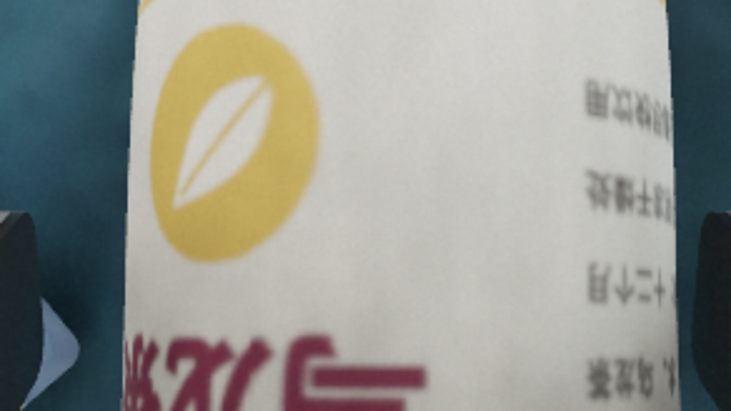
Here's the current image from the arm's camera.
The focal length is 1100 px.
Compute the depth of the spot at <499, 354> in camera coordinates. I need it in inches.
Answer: 4.0 inches.
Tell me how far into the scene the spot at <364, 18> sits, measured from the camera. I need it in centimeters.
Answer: 10.4 centimeters.
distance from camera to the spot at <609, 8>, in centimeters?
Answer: 11.1 centimeters.
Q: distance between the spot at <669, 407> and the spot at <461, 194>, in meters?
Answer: 0.035 meters.
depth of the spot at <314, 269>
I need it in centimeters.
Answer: 10.3 centimeters.
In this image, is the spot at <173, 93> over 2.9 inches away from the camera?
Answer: Yes.
